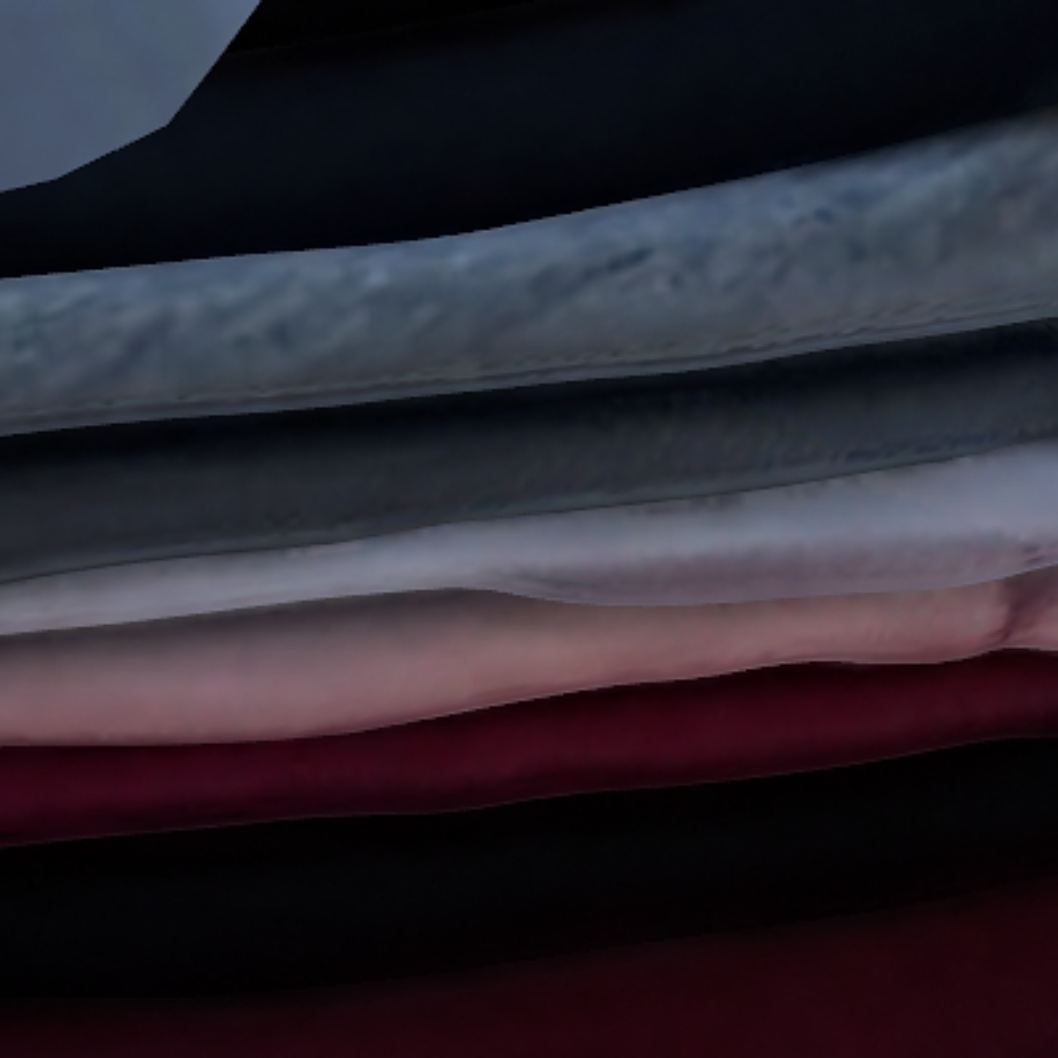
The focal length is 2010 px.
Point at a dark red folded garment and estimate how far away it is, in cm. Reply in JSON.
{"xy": [30, 789], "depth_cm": 19.8}
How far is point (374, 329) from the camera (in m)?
0.175
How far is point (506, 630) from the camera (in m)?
0.208
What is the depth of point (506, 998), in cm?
21.0
